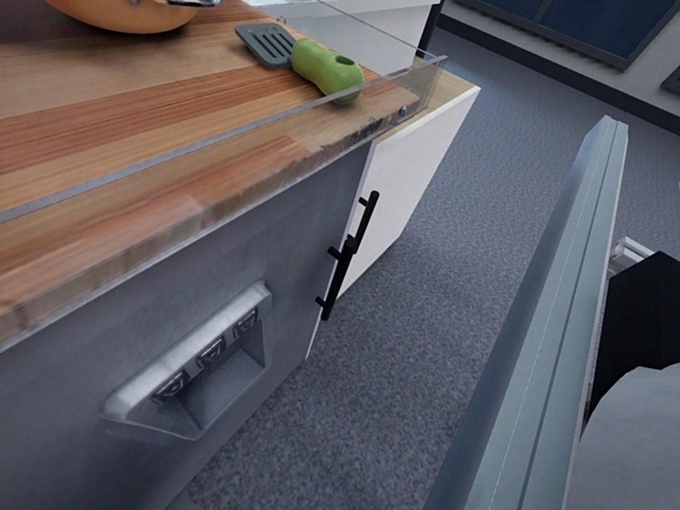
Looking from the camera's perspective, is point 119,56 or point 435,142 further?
point 435,142

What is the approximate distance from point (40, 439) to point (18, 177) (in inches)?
4.91

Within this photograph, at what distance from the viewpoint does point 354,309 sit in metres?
0.756

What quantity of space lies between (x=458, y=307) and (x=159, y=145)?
0.851m

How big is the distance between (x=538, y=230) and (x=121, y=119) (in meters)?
1.335

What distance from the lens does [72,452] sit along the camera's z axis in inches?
6.22

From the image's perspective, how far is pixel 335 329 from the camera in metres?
0.714

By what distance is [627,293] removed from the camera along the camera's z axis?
0.090 m

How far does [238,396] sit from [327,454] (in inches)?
13.33

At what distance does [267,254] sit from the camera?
19.3 cm

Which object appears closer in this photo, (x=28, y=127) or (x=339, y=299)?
(x=28, y=127)

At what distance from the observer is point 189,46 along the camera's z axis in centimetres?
16.3

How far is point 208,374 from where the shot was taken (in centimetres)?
32.3

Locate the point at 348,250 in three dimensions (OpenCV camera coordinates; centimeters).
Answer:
(0.8, -0.4, 26.5)

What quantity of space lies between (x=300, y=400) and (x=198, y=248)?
0.565 metres

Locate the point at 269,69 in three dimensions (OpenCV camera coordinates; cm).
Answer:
(-4.1, -10.9, 16.6)

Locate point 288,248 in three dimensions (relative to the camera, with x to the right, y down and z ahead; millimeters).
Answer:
(-39, -5, 214)

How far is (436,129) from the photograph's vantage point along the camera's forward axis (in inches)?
19.12

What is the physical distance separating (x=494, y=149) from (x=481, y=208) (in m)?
0.539

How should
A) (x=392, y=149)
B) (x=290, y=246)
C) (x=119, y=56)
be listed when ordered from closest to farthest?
(x=119, y=56), (x=290, y=246), (x=392, y=149)

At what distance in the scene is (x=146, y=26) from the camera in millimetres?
148

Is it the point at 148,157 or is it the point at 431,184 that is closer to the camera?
the point at 148,157

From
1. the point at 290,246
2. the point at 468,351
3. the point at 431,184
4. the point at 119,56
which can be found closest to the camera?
the point at 119,56
